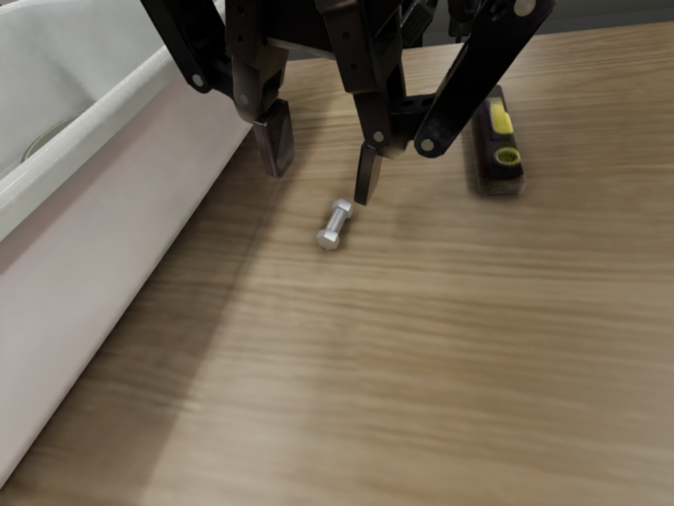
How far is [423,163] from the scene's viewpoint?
22.9cm

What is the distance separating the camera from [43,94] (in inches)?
12.78

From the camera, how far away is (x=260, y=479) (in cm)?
13.4

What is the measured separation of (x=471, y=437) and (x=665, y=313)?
106 millimetres

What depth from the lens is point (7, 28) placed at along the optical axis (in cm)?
29.5

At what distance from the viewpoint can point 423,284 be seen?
0.174 m

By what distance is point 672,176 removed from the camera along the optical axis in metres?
0.189

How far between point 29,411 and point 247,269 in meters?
0.116

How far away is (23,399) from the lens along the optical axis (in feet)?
0.468

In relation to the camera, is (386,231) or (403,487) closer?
(403,487)

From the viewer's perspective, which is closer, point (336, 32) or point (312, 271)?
point (336, 32)

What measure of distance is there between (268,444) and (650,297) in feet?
0.615

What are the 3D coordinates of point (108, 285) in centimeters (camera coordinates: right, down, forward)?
(-12.1, 1.7, 17.3)

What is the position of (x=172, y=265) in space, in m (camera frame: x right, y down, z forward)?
(-0.107, 0.008, 0.211)

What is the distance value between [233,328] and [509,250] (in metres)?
0.157

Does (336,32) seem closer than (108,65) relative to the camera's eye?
Yes

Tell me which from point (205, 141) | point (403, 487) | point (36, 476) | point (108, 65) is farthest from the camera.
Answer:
point (108, 65)

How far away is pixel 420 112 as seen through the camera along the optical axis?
0.387 feet

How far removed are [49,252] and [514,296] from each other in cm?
21.6

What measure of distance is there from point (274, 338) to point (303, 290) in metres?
0.030

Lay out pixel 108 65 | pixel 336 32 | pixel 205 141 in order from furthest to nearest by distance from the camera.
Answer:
pixel 108 65, pixel 205 141, pixel 336 32

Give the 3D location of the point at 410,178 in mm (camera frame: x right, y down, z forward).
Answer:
(50, -51, 222)

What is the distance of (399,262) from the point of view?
185 mm
